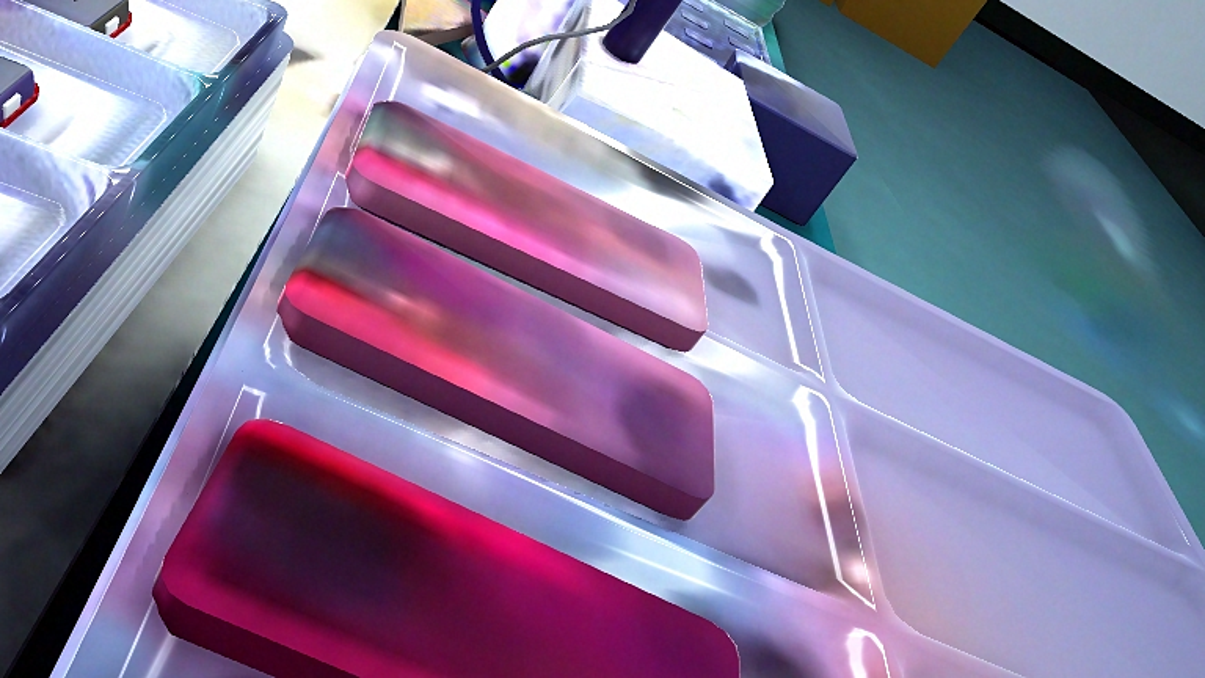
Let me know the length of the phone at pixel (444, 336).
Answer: 12 centimetres
